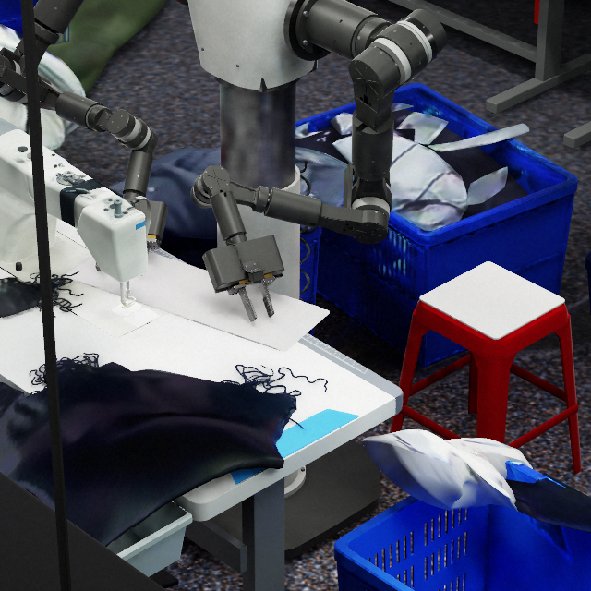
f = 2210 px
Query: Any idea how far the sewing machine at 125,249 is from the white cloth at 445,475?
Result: 2.5 feet
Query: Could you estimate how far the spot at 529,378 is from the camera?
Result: 17.1 feet
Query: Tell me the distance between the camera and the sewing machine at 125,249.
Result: 13.9 feet
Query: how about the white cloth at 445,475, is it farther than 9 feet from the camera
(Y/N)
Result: Y
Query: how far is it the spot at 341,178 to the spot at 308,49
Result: 3.8 feet
